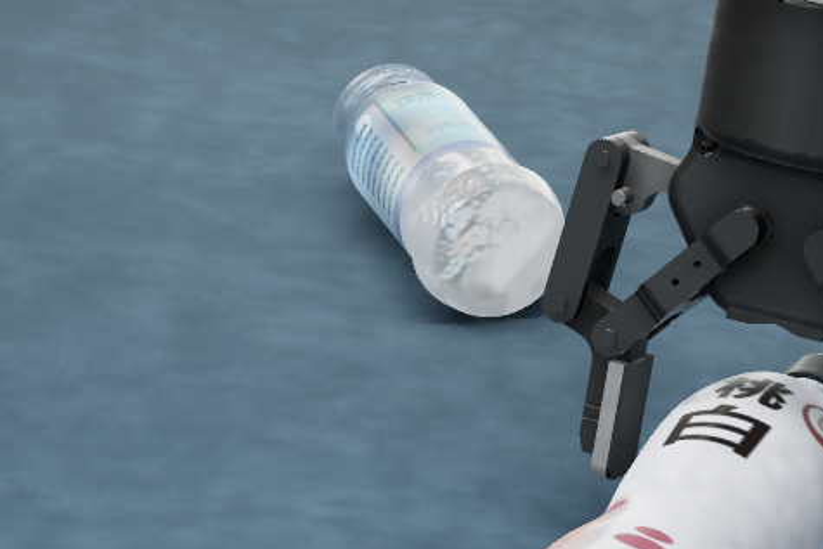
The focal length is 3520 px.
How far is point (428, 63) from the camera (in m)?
1.457
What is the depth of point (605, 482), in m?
1.146
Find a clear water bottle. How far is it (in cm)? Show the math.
Position in the image: (425, 151)
Endpoints: (405, 250), (505, 150)
Size in the image = sqrt((505 - 405)^2 + (250 - 150)^2) = 141 px
True size ≈ 5.1 cm
Depth = focal length * true size / size in the image = 3520 * 5.1 / 141 = 127.3 cm
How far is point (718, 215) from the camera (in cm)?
105.5
